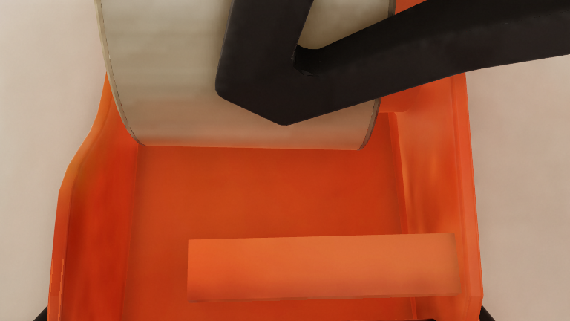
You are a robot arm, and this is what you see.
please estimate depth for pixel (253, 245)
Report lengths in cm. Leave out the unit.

10.0

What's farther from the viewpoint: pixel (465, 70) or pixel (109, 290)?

pixel (109, 290)

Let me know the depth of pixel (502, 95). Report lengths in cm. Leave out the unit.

17.7

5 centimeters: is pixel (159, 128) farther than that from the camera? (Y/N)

Y

